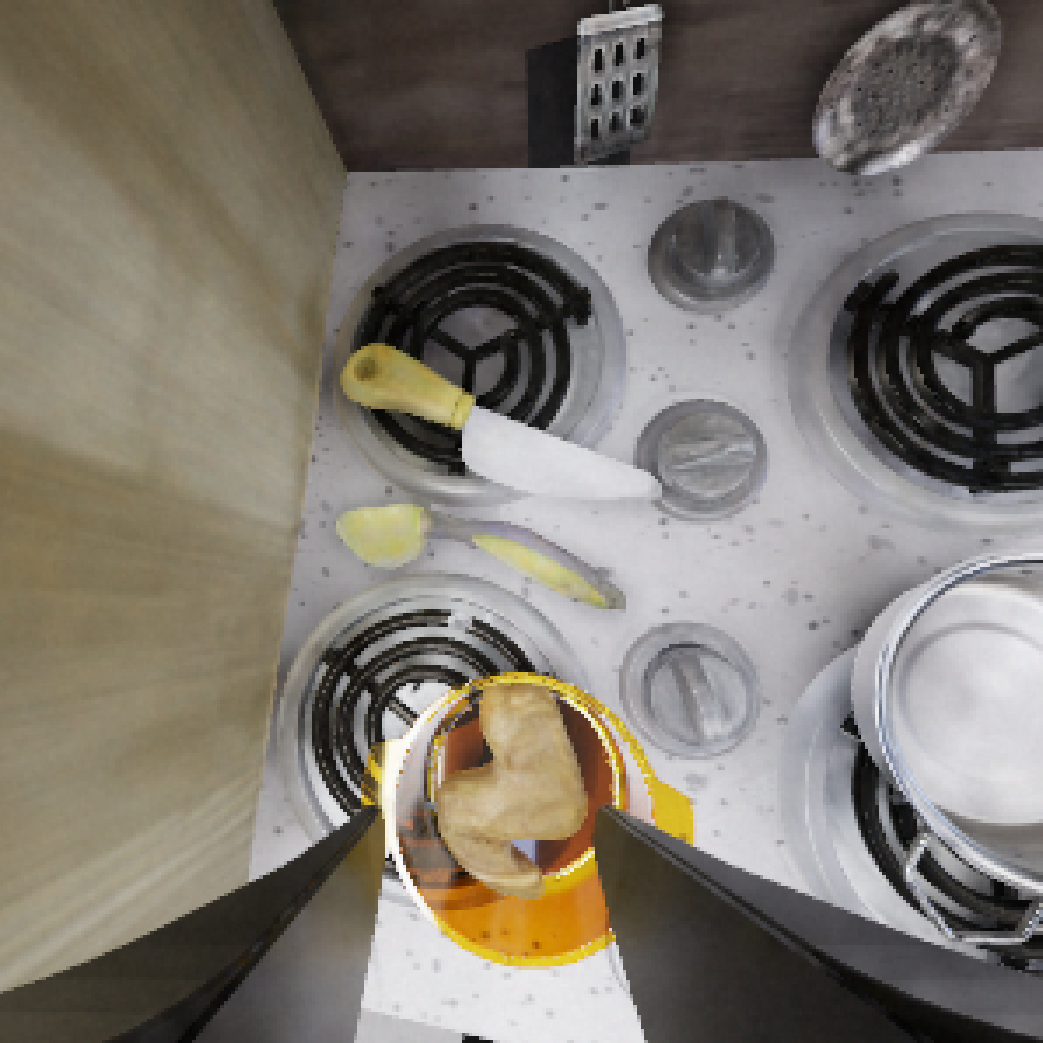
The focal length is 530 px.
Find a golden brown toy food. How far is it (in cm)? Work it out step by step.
Location: (516, 778)
Edge pixels: (476, 876), (557, 707)
Size in pixels = √((557 - 476)² + (876 - 707)²) = 187 px
Actual size ≈ 6.7 cm
Distance = focal length × actual size / size in pixels = 530 × 6.7 / 187 = 19.0 cm
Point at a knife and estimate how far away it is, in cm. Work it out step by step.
Location: (397, 376)
Edge pixels: (346, 366), (617, 500)
Size in pixels = √((617 - 346)² + (500 - 366)²) = 302 px
Actual size ≈ 12.4 cm
Distance = focal length × actual size / size in pixels = 530 × 12.4 / 302 = 21.8 cm
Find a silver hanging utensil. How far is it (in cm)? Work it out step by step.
Location: (624, 29)
Edge pixels: (577, 82), (657, 85)
Size in pixels = √((657 - 577)² + (85 - 82)²) = 80 px
Actual size ≈ 3.0 cm
Distance = focal length × actual size / size in pixels = 530 × 3.0 / 80 = 19.9 cm
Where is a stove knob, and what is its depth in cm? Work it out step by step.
Location: (698, 474)
Edge pixels: (670, 489), (736, 423)
Size in pixels = √((736 - 670)² + (489 - 423)²) = 93 px
Actual size ≈ 3.7 cm
Distance = focal length × actual size / size in pixels = 530 × 3.7 / 93 = 21.1 cm
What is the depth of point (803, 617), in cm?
21.4
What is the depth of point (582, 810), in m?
0.184
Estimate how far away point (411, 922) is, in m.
0.220
